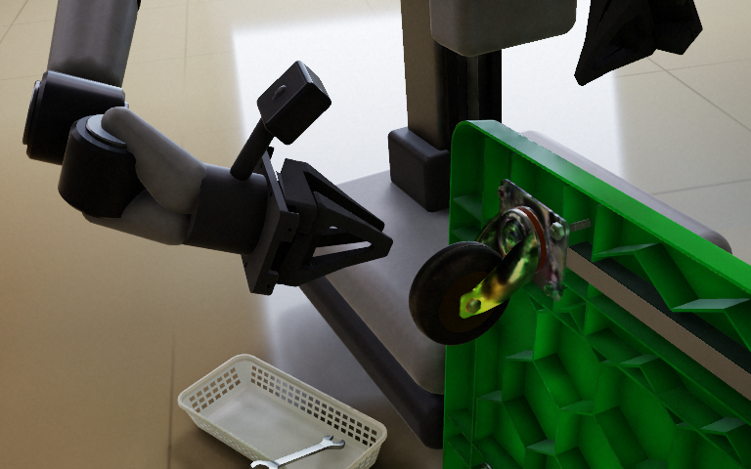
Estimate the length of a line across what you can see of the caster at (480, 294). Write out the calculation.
Physical size ≈ 14.8 cm
Opposite edges: (436, 342), (556, 213)
Size in the image = √((556 − 436)² + (342 − 213)²) = 176 px
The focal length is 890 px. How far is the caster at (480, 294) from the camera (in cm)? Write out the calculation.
Distance = focal length × physical size ÷ size in the image = 890 × 14.8 ÷ 176 = 74.8 cm
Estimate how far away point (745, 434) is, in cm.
60.6
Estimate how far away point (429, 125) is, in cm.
123.7
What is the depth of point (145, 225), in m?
0.582
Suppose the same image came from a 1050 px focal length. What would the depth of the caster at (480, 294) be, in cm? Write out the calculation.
Distance = focal length × physical size ÷ size in the image = 1050 × 14.8 ÷ 176 = 88.3 cm
